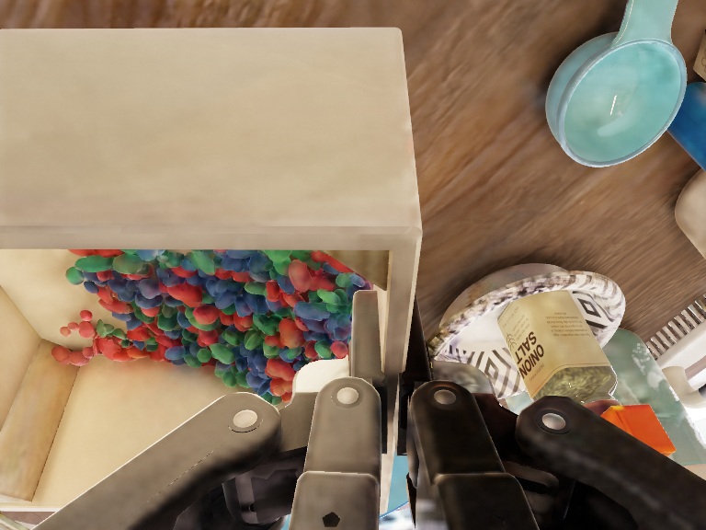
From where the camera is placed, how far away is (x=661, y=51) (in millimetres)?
258

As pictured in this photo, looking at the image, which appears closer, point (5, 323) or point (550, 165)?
point (5, 323)

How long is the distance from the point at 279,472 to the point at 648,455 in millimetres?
61

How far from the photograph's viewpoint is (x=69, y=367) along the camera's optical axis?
0.692 ft

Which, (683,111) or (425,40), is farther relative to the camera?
(683,111)

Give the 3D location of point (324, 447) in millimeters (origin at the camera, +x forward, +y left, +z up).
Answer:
(92, 5, -30)

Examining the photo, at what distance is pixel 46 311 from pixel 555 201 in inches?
11.22

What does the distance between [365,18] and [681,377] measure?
44.1 cm

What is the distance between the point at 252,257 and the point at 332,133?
0.081m

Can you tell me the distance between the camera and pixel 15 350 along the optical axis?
193mm

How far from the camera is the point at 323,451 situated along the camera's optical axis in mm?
92

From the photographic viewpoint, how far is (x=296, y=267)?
168 millimetres

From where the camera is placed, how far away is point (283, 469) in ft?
0.328

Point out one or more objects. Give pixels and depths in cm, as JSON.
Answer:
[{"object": "blue measuring spoon", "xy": [632, 106], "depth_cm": 28.7}]

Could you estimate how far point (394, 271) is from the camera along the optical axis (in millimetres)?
90

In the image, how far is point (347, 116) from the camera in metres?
0.101

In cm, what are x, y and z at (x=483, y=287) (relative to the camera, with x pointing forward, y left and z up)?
(37.7, -8.7, -1.5)

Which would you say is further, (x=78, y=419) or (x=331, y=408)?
(x=78, y=419)
